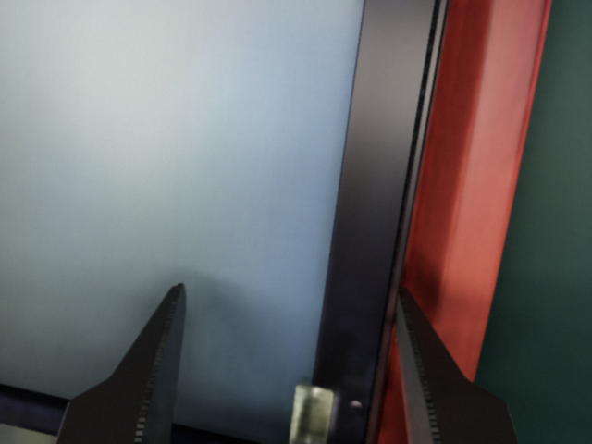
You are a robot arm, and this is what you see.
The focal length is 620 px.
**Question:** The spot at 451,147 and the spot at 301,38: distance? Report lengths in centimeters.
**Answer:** 4.7 cm.

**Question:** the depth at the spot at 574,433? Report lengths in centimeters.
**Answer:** 18.4 cm.

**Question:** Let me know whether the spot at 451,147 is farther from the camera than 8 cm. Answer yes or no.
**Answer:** Yes.

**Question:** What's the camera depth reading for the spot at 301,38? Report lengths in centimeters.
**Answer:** 12.3 cm.

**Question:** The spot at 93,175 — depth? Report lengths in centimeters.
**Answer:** 13.9 cm.

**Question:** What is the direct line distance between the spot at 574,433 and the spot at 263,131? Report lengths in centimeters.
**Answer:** 13.3 cm.

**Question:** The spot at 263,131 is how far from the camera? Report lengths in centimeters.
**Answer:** 12.9 cm.

